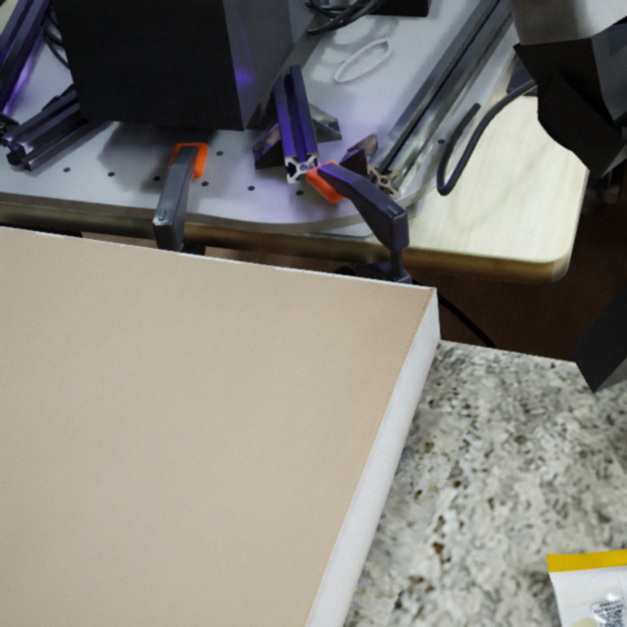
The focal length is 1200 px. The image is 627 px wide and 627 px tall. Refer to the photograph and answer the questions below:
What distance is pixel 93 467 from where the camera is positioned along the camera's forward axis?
61.1cm

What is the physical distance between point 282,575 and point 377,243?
399mm

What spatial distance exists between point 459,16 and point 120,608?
735 mm

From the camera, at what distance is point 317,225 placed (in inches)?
36.12

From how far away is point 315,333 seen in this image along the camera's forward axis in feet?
2.190

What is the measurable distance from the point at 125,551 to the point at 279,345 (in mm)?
150

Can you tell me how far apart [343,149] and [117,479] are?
450mm

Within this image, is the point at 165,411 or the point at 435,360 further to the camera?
the point at 435,360

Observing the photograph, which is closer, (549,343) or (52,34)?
(52,34)

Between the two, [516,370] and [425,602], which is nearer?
[425,602]

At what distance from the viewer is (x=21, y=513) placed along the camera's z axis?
59.4 centimetres

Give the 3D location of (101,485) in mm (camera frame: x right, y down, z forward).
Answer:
(-106, 86, 602)

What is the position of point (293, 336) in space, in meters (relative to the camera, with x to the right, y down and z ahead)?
(-0.011, 0.013, 0.668)

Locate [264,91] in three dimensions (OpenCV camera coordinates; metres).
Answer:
(-0.041, -0.182, 0.990)

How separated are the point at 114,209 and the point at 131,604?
468mm

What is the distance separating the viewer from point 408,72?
1.053m

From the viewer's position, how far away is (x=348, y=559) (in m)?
0.578

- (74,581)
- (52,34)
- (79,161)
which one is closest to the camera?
(74,581)

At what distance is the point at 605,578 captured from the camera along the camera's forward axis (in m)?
0.567

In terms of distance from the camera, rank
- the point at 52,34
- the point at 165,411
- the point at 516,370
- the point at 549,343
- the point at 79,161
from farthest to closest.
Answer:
the point at 549,343, the point at 52,34, the point at 79,161, the point at 516,370, the point at 165,411

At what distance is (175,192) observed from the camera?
2.980 ft

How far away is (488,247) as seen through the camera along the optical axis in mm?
890

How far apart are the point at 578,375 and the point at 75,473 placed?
0.925 ft
